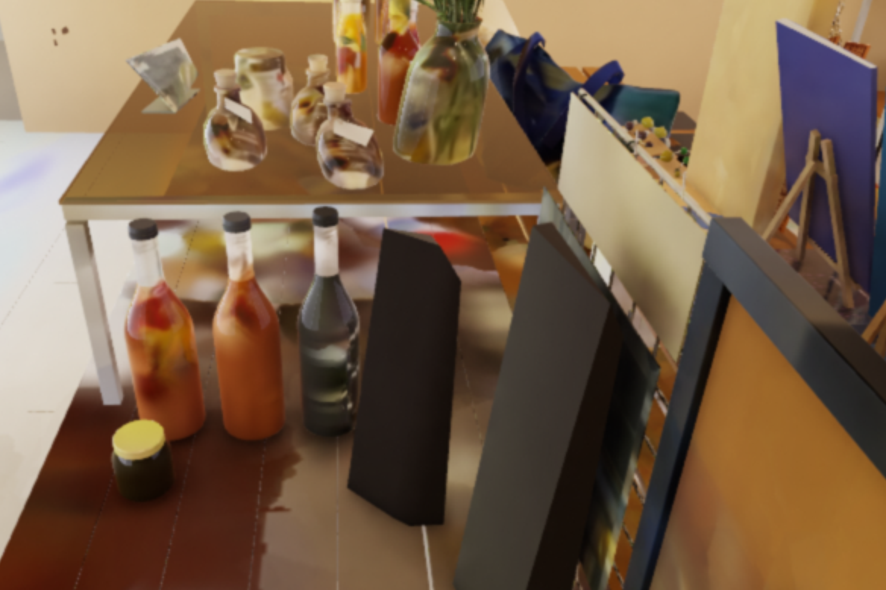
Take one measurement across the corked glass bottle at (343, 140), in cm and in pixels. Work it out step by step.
Actual span ≈ 13.9 cm
Endpoints: (325, 83), (360, 189)
Span in pixels = √((360 - 325)² + (189 - 83)²) = 112 px
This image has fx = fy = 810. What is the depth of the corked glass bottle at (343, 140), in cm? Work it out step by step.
Distance from the camera = focal length × actual span / span in pixels = 810 × 13.9 / 112 = 100.5 cm
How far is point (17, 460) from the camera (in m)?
1.764
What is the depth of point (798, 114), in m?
0.736
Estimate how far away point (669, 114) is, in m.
1.262
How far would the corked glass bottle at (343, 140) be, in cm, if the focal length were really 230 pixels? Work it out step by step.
Distance from the camera = focal length × actual span / span in pixels = 230 × 13.9 / 112 = 28.5 cm
